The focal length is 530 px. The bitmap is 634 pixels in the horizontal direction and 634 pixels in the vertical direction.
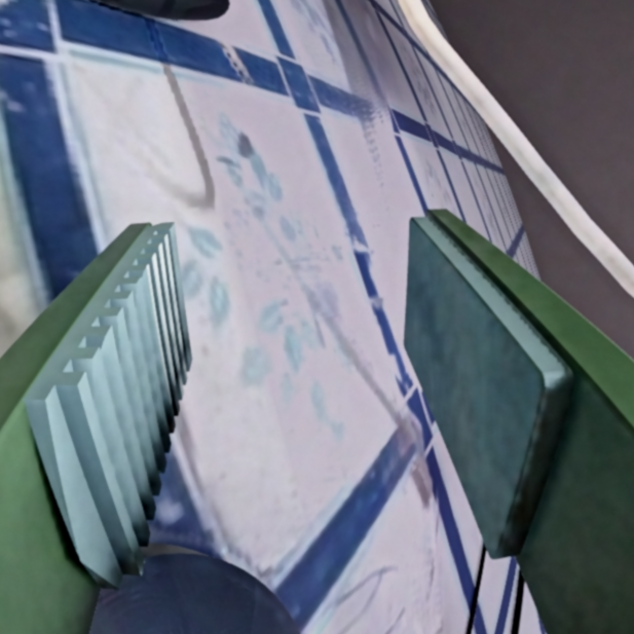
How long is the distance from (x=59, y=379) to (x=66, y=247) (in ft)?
0.353

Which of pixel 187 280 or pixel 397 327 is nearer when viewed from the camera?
pixel 187 280

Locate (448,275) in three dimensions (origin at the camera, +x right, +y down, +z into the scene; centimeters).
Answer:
(1.6, -0.5, 6.1)

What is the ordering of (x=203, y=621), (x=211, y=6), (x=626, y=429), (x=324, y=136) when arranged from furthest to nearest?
(x=324, y=136) > (x=211, y=6) > (x=203, y=621) > (x=626, y=429)

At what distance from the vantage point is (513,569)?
462 mm

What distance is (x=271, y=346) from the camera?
0.676 feet

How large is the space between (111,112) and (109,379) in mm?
144

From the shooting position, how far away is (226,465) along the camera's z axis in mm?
164

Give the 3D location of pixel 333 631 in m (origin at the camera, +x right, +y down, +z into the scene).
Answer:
(0.008, 0.127, 0.187)

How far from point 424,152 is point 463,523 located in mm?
418

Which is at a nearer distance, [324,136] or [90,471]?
[90,471]

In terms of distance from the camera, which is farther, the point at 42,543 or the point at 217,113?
the point at 217,113

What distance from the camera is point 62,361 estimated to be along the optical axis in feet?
0.132

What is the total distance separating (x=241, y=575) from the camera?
13.5 centimetres

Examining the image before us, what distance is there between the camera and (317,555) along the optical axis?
19.3 cm

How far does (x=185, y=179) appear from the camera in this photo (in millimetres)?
186

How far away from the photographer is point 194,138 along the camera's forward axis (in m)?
0.197

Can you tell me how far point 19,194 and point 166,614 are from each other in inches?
4.37

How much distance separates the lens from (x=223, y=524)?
6.10 inches

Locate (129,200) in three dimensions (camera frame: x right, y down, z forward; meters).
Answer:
(-0.059, -0.037, 0.157)

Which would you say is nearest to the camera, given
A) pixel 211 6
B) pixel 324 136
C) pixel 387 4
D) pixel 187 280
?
pixel 187 280

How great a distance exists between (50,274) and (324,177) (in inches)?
8.02

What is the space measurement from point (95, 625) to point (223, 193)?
162mm
